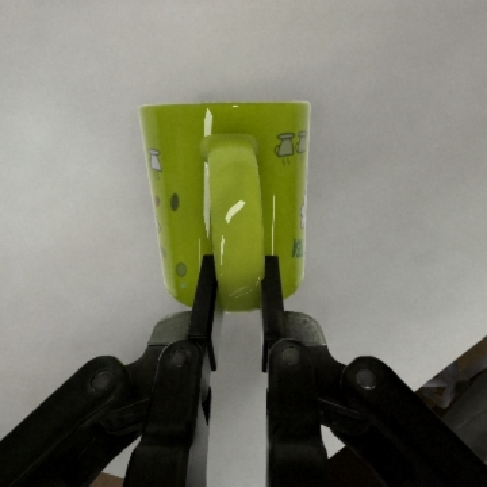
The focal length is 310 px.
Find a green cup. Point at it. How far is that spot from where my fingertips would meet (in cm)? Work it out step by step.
Where the fingertips would meet: pixel (242, 272), depth: about 12.4 cm
Green cup: pixel (206, 179), depth: about 12.7 cm
Forward = object depth - fingertip depth = 12.7 - 12.4 = 0.3 cm
Right of the fingertips: about -1.5 cm
Down from the fingertips: about -3.8 cm
Distance = sqrt(forward^2 + right^2 + down^2) = sqrt(0.3^2 + (-1.5)^2 + (-3.8)^2) = 4.1 cm
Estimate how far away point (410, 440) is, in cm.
6.7
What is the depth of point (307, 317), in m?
0.098
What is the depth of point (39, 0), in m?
0.170
